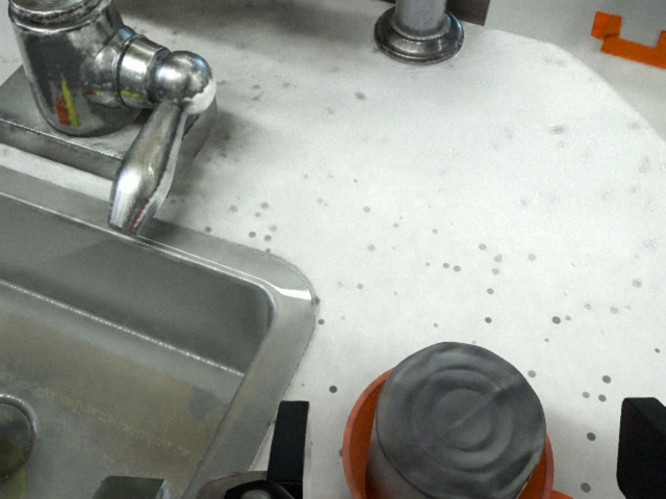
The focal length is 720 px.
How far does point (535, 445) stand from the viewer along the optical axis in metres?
0.176

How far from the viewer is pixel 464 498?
16.8 cm

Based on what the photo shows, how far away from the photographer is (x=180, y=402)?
1.061 ft

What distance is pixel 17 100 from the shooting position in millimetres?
313

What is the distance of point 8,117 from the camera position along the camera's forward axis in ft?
1.006

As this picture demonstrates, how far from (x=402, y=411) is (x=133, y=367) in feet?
0.618

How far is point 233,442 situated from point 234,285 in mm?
65

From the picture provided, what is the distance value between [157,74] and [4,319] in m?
0.155

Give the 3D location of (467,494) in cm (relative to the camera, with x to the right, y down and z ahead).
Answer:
(3.2, 5.7, 16.9)

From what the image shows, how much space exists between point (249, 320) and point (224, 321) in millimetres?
15

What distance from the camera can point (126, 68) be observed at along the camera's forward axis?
27.4 centimetres

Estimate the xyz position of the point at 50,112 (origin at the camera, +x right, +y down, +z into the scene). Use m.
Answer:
(-0.113, -0.055, 0.290)

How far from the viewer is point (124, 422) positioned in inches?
12.53

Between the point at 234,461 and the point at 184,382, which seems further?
the point at 184,382

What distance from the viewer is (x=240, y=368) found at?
33.1cm

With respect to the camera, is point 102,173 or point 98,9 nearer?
point 98,9

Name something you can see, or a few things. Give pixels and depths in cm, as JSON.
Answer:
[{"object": "tap lever", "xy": [138, 195], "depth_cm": 26.4}]
